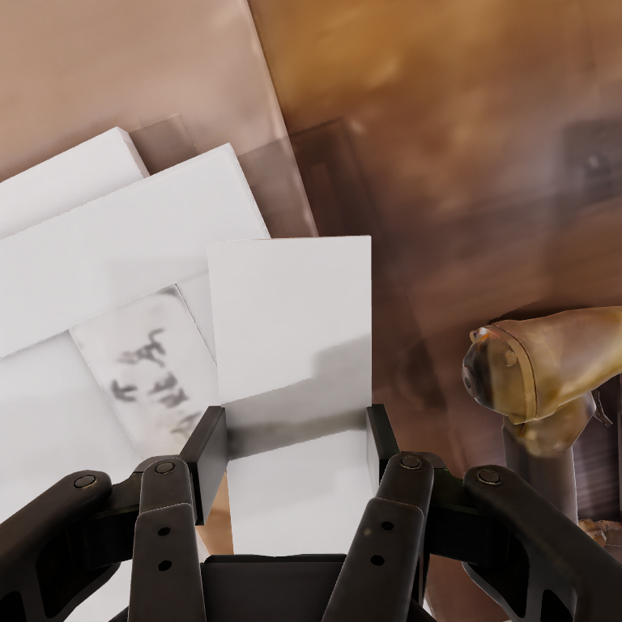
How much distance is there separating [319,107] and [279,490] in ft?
0.626

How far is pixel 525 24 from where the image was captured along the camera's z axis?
0.752 feet

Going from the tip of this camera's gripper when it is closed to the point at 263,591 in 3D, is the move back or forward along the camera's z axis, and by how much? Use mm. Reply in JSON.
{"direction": "back", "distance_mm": 84}

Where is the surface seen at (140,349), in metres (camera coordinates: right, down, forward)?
(-0.086, 0.019, 0.217)

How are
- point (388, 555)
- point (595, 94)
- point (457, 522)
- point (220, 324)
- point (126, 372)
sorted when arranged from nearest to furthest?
1. point (388, 555)
2. point (457, 522)
3. point (220, 324)
4. point (126, 372)
5. point (595, 94)

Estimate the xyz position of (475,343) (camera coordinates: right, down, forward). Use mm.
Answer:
(93, 19, 243)

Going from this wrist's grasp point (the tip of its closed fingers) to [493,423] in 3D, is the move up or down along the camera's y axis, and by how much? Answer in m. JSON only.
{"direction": "down", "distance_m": 0.030}

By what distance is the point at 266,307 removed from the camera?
145mm

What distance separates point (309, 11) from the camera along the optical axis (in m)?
0.221

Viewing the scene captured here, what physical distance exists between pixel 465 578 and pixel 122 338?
0.281 metres

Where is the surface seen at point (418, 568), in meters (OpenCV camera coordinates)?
(0.022, 0.052, 0.087)

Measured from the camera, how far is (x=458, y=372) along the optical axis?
10.55 inches

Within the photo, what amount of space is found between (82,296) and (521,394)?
0.225 m

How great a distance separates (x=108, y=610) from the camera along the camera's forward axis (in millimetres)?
254

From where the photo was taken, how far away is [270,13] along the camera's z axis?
0.720ft

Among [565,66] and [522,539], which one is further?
[565,66]

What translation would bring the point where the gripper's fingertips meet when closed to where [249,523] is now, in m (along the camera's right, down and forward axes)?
(-0.019, 0.038, 0.002)

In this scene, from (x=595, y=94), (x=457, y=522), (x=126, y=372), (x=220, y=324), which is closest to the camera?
(x=457, y=522)

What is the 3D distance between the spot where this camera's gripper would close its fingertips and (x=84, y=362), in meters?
0.129

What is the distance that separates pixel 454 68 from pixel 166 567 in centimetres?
25.7

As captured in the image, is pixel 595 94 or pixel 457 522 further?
pixel 595 94

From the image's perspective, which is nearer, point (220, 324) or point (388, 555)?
point (388, 555)

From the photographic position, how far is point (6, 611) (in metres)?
0.091

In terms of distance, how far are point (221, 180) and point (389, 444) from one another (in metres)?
0.143

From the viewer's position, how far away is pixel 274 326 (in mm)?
147

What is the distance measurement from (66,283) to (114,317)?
0.027 meters

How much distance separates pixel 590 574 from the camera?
77mm
